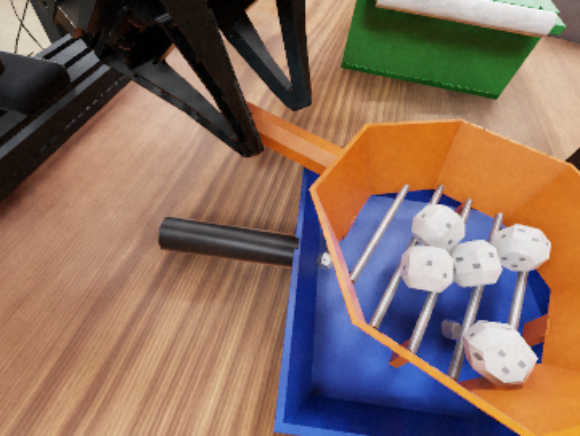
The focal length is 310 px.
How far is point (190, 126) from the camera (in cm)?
23.2
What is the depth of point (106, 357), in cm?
13.5
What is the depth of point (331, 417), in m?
0.113
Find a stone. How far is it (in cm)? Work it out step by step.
Location: (518, 255)
Endpoints: (518, 270), (523, 225)
Size in pixels = √((523 − 518)² + (270 − 225)²) = 45 px
Real size ≈ 2.2 cm
Distance from the camera = focal length × real size / size in pixels = 310 × 2.2 / 45 = 15.2 cm
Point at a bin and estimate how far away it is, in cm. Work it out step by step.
Location: (394, 31)
Endpoints: (356, 0), (541, 38)
Size in pixels = √((541 − 356)² + (38 − 0)²) = 189 px
Real size ≈ 15.0 cm
Distance from the camera = focal length × real size / size in pixels = 310 × 15.0 / 189 = 24.6 cm
